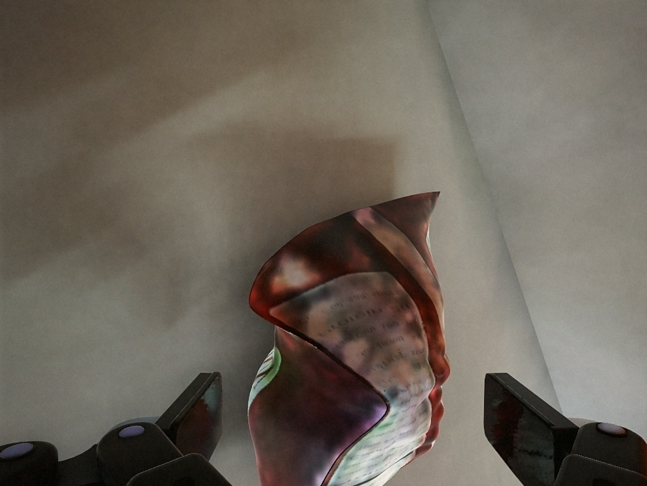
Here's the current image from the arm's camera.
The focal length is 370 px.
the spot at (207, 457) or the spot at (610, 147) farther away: The spot at (610, 147)
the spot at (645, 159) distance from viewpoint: 20 centimetres
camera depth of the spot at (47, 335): 12 centimetres
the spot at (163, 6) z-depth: 14 centimetres
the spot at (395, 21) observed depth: 21 centimetres
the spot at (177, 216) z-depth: 14 centimetres
